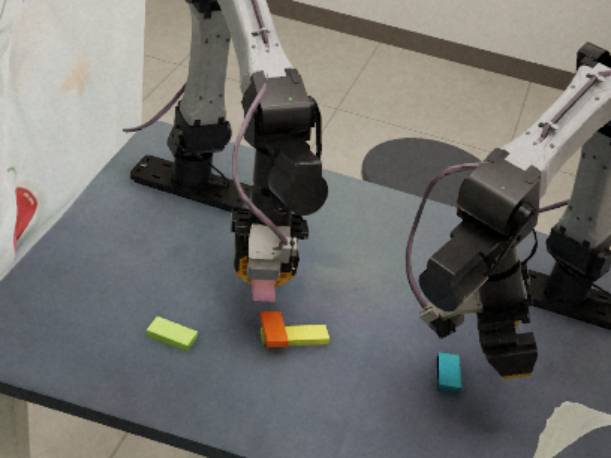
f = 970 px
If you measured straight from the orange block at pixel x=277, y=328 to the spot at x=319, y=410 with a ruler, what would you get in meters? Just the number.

0.14

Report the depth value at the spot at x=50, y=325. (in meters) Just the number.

1.32

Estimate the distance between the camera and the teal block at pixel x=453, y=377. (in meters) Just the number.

1.33

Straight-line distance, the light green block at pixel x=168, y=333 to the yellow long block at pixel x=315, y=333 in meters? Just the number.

0.20

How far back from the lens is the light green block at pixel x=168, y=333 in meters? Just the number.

1.32

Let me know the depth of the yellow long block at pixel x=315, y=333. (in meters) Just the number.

1.36

